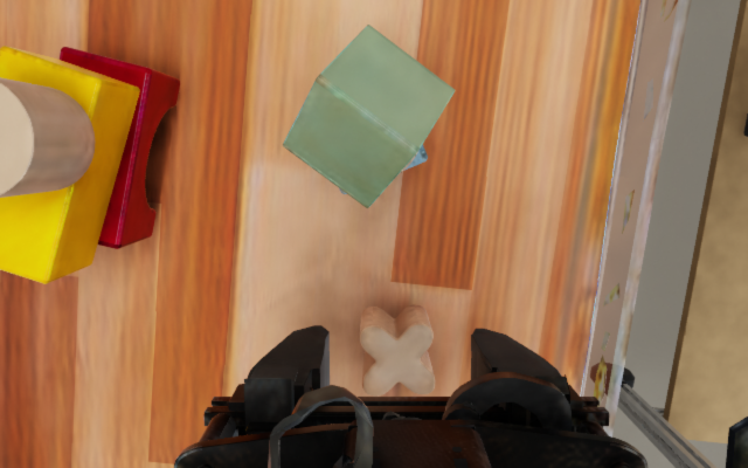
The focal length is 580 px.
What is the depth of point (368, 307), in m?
0.227
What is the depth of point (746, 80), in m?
0.571
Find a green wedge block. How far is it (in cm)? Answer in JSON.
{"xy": [360, 101], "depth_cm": 13.9}
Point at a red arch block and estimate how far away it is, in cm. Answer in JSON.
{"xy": [157, 96], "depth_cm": 19.5}
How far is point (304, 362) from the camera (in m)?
0.158
